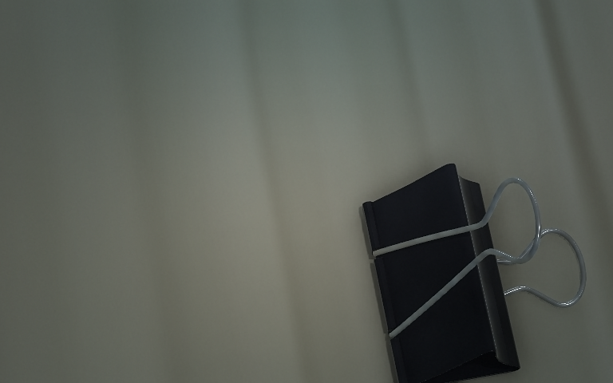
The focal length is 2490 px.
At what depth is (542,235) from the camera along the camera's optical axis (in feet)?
2.050

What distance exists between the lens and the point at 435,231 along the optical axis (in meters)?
0.612

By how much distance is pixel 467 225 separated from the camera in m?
0.607

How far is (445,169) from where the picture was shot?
0.613 meters

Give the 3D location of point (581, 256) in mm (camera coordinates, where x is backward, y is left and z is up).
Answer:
(-622, -69, -16)

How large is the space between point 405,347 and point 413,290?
0.047 feet

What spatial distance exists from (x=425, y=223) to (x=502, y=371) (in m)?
0.041

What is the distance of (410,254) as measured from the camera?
0.616m

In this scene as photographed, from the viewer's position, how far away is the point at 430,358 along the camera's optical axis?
23.83 inches

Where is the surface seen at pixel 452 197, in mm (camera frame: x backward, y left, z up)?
(-610, -36, -1)

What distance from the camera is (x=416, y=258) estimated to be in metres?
0.614

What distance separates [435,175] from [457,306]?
34 millimetres

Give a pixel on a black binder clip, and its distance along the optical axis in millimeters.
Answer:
(440, 294), 602 millimeters

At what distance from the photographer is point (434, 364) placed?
604mm
